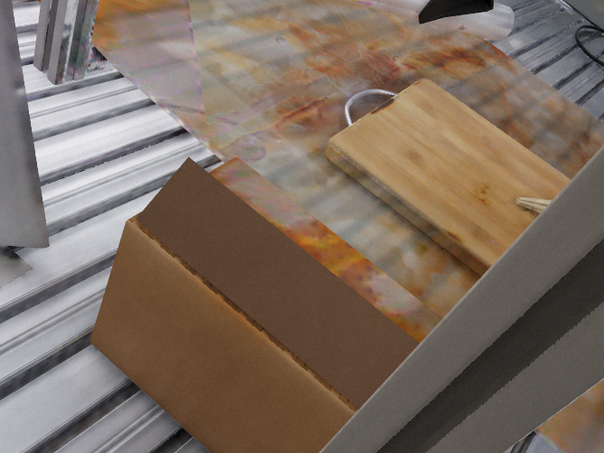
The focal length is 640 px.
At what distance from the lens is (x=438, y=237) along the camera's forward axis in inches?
22.28

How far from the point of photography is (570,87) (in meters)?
0.979

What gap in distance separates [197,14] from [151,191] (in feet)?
0.908

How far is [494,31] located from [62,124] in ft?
1.722

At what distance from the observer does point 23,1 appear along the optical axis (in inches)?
23.36

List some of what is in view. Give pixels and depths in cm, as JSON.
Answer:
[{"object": "wooden cutting board", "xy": [417, 151], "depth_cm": 63.6}]

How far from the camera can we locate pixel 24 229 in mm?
370

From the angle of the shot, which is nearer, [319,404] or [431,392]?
[431,392]

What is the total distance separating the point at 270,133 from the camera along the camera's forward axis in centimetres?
58.8

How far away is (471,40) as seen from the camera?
0.949 meters

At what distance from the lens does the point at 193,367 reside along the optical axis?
325mm

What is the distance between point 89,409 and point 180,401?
51mm

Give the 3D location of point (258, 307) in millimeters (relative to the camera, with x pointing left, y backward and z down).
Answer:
(20, -286, 37)

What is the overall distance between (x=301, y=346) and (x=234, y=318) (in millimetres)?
34

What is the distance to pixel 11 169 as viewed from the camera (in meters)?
0.329

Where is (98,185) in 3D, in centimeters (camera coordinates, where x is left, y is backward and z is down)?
(14.8, -46.2, -3.0)

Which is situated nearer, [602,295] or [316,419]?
[602,295]

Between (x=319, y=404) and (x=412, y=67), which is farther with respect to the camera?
(x=412, y=67)
